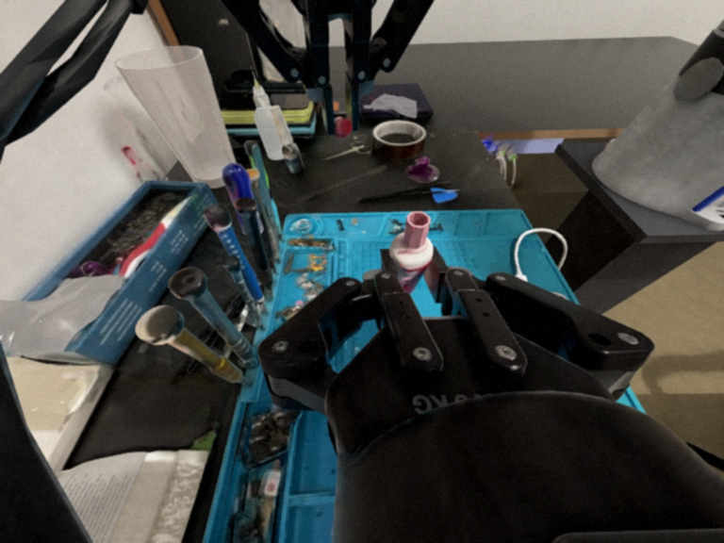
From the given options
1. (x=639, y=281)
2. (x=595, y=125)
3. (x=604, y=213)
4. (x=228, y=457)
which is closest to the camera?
(x=228, y=457)

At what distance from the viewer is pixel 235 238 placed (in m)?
0.16

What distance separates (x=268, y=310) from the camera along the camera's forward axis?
23.0 centimetres

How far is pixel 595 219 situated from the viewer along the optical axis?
1.300 feet

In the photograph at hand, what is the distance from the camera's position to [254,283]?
0.616 feet

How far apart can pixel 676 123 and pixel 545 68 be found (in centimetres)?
56.2

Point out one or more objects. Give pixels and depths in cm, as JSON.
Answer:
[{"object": "blue-grey screwdriver", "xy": [195, 283], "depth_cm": 11.6}, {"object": "translucent plastic cup", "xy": [162, 86], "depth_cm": 25.5}, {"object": "bottle", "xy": [410, 270], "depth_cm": 15.0}, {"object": "gold screwdriver", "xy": [169, 332], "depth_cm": 10.0}]

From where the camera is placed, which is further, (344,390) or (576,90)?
(576,90)

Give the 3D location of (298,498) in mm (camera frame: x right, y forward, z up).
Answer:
(-40, 157, -141)

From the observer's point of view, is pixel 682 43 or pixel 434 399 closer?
pixel 434 399

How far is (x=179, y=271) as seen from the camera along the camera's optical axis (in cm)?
12.0

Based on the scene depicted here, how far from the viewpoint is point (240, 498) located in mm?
162

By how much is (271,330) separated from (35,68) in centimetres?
19.8

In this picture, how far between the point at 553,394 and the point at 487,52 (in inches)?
40.69

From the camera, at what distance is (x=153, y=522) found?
0.485ft

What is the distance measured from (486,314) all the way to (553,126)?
55.2cm

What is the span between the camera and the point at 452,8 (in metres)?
0.76

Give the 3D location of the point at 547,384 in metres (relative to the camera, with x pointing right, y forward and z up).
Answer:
(0.054, 0.073, -0.033)
